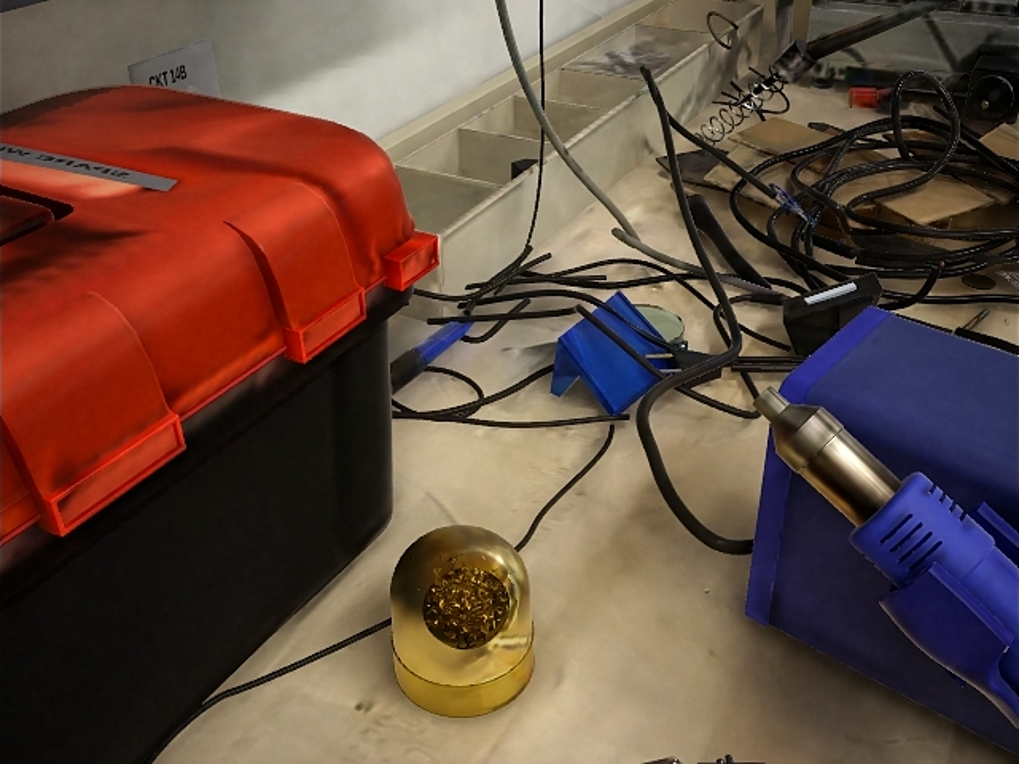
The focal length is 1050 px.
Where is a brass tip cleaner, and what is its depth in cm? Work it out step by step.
Location: (467, 586)
Edges: (462, 525), (462, 717)
Apparent size = 717 - 525 = 192 px
Actual size ≈ 8.6 cm
Distance from the camera = focal length × actual size / apparent size = 1050 × 8.6 / 192 = 47.0 cm
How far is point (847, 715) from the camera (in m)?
0.470
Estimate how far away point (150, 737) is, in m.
0.451
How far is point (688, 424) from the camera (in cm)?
66.2
